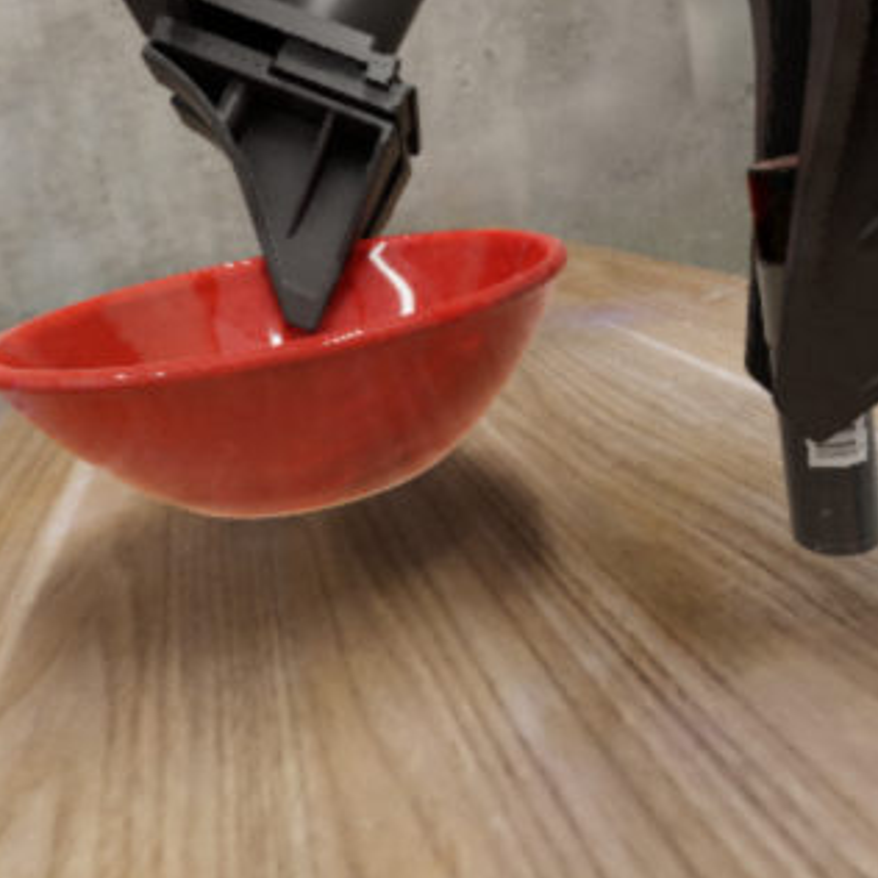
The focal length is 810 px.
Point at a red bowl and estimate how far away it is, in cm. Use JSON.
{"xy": [254, 401], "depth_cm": 16.3}
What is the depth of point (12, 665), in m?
0.231
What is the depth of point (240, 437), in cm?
17.0
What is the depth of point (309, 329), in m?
0.295
